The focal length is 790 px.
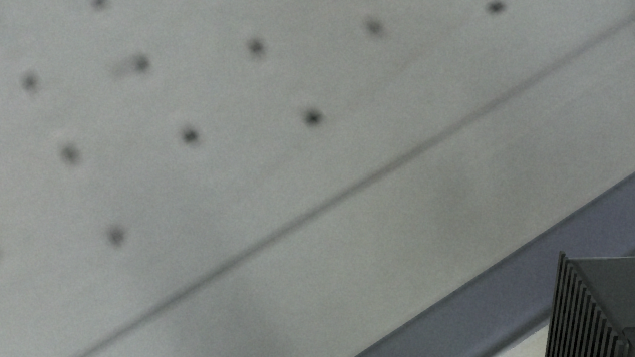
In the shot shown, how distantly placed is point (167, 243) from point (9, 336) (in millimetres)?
58

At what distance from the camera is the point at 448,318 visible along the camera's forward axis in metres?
0.239

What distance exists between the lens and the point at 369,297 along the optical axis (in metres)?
0.243

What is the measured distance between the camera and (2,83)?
0.298m

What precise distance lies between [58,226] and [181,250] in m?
0.045

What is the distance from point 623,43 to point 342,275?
129 mm

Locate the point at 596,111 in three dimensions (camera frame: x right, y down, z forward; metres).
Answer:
(0.093, -0.022, 0.266)

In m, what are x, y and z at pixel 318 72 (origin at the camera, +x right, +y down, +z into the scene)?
(0.000, -0.038, 0.285)

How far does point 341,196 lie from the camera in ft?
0.854

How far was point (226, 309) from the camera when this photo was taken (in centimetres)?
24.5

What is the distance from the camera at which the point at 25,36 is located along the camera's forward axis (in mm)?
308

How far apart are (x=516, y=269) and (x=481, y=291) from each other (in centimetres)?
1.3

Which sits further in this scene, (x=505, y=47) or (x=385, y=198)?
(x=505, y=47)

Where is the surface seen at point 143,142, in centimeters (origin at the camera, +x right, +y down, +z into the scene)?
(-6.2, -1.3, 27.8)

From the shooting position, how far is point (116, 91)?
290 mm

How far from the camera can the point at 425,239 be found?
9.84 inches

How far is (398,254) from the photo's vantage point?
248mm

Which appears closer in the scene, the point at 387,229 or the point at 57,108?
the point at 387,229

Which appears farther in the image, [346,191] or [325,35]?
[325,35]

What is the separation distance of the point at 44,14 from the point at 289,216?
0.138m

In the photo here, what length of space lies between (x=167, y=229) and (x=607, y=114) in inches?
5.96
